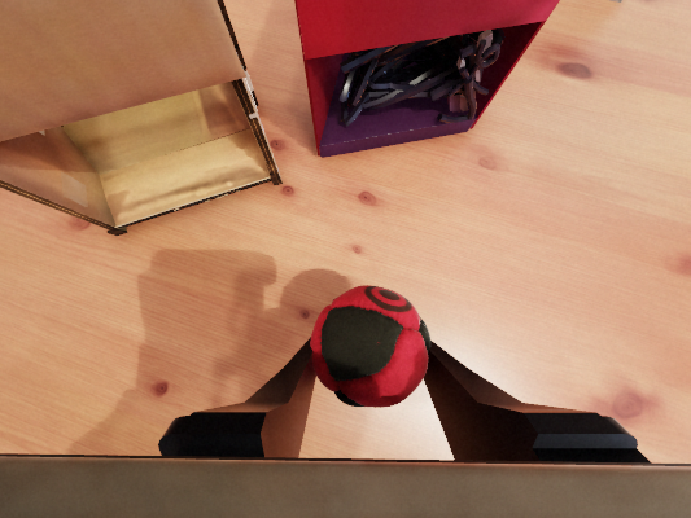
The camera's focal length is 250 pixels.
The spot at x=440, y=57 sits 20.8 centimeters from the camera.
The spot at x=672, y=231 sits 22.5 centimeters from the camera.
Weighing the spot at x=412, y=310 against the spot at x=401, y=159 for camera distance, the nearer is the spot at x=412, y=310.
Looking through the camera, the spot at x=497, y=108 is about 25.4 centimeters away.
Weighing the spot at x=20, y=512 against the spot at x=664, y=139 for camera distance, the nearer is the spot at x=20, y=512.
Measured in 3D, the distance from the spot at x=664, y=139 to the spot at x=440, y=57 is 24.0 centimeters.
